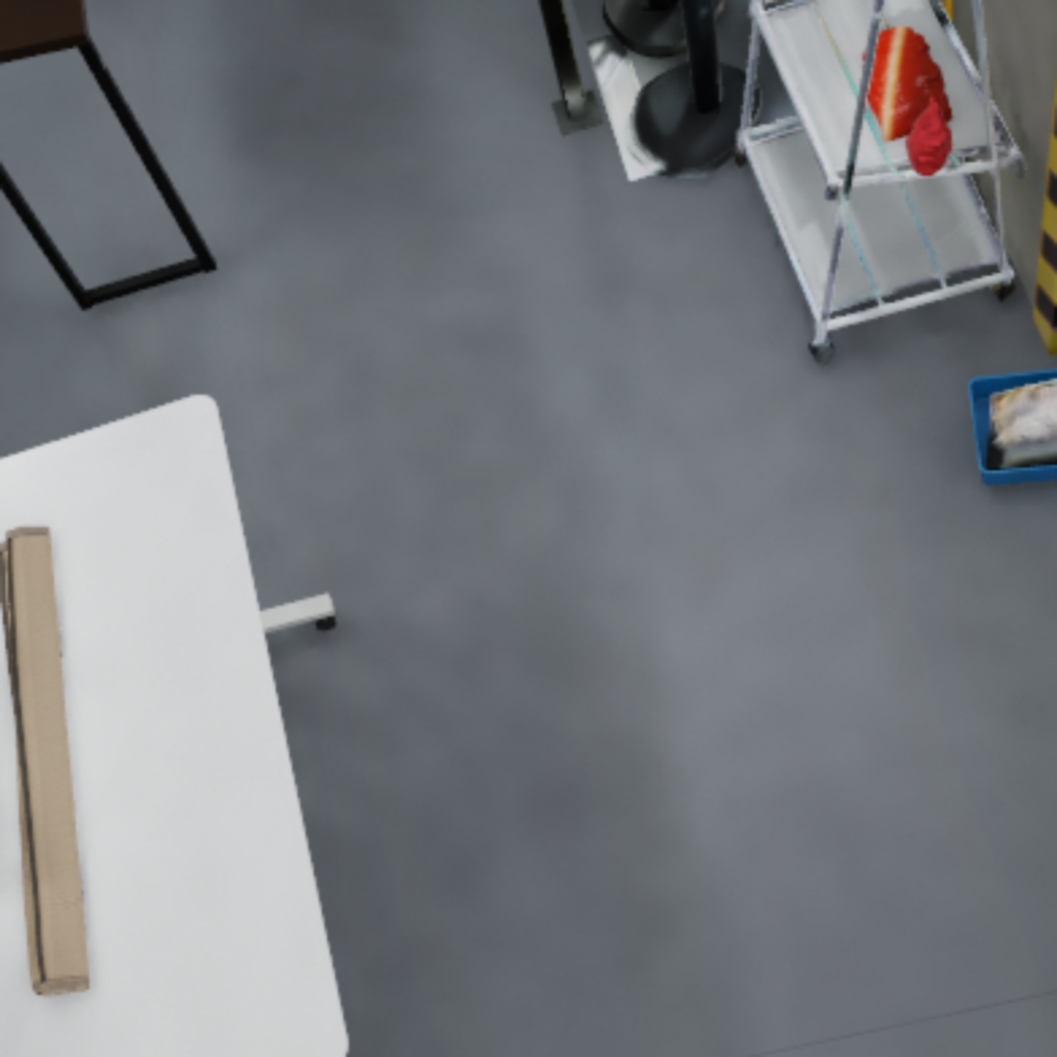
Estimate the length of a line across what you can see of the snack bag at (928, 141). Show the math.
Physical size ≈ 12.5 cm
Edge pixels: (928, 106), (928, 175)
Size in the image = 175 - 106 = 69 px
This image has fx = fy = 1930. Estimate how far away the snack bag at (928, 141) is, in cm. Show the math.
Depth = focal length × physical size / size in the image = 1930 × 12.5 / 69 = 349.6 cm
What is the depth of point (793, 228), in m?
4.045
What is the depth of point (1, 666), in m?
3.227
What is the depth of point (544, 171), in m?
4.380
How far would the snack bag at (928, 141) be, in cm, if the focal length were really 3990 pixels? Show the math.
Depth = focal length × physical size / size in the image = 3990 × 12.5 / 69 = 722.8 cm
